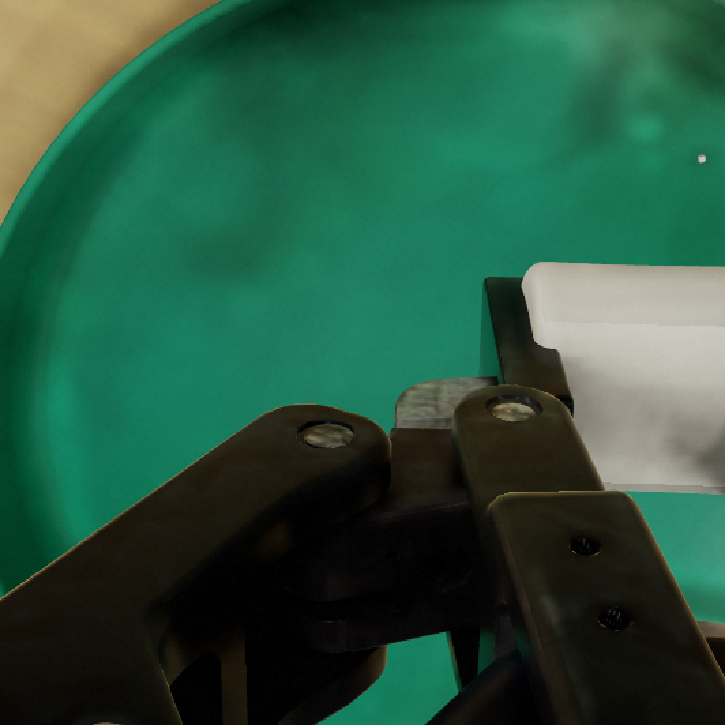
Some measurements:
The photo places the spot at (266, 634) at a depth of 123 mm.
Taking depth into account, the spot at (266, 634) and the spot at (175, 560) are 24 mm apart.
The distance from the camera to the spot at (470, 299) is 238 mm.
The camera is separated from the spot at (127, 15) by 225 mm.
The nearer to the camera, of the spot at (408, 244) and the spot at (175, 560), is the spot at (175, 560).
distance from the spot at (408, 244) to the spot at (470, 299) is roughly 16 mm
